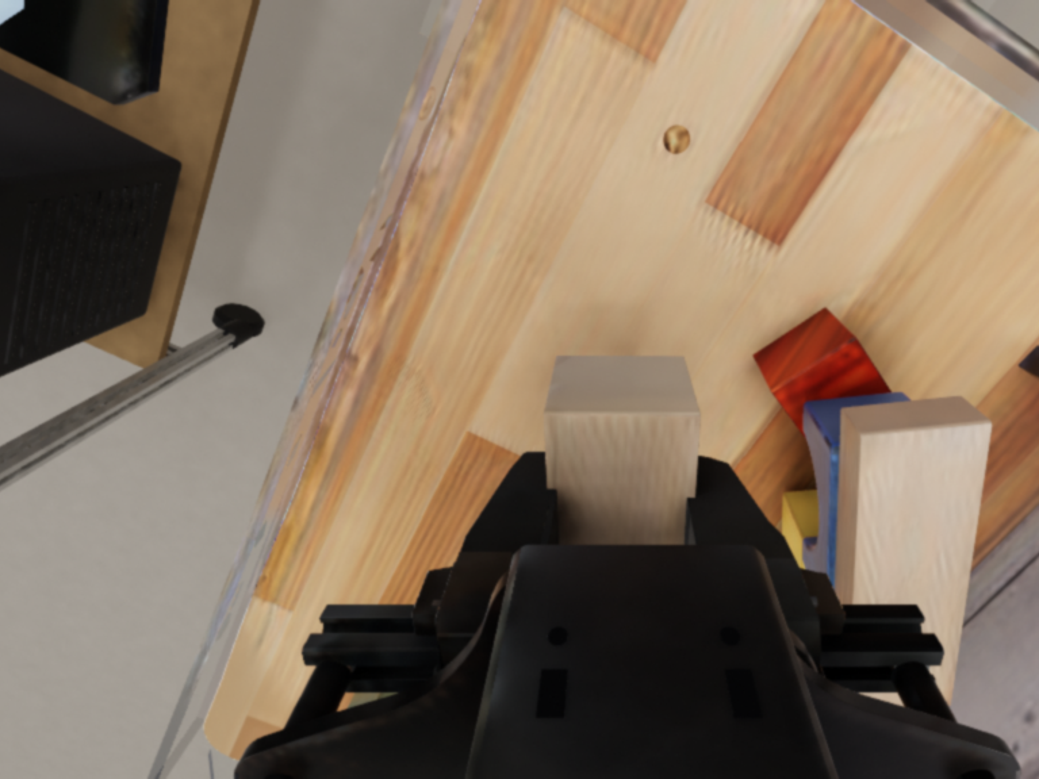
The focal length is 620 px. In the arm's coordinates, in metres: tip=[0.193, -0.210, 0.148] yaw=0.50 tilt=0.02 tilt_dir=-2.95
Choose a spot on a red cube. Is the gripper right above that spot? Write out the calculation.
Red cube: pixel (813, 363)
Spot straight below the gripper: (621, 365)
Error right in the image ≈ 0.056 m
Error up in the image ≈ 0.014 m
Image right, in the arm's axes = (cos(yaw), sin(yaw)) = (cos(0.50), sin(0.50)) = (0.878, 0.479)
Image up, in the arm's axes = (-sin(yaw), cos(yaw)) = (-0.479, 0.878)
Move = error right × image right + error up × image up = 0.056 × (0.878, 0.479) + 0.014 × (-0.479, 0.878) = (0.042, 0.039) m
Goal = tip + move = (0.193, -0.210) + (0.042, 0.039) = (0.235, -0.171) m
Distance to move = √(0.042² + 0.039²) = 0.057 m
Lined up (within 0.02 m)? 0.057 ≥ 0.02, so no
